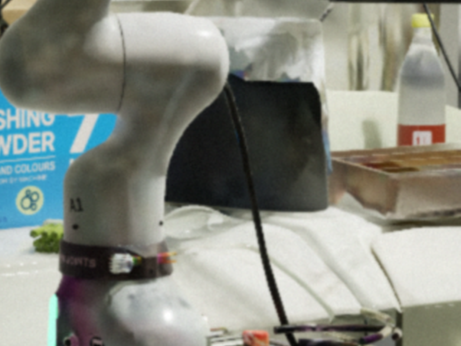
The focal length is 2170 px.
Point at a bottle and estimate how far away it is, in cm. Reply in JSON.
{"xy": [412, 124], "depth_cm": 325.5}
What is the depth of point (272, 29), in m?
2.892
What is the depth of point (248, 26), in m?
2.894
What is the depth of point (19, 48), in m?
2.299
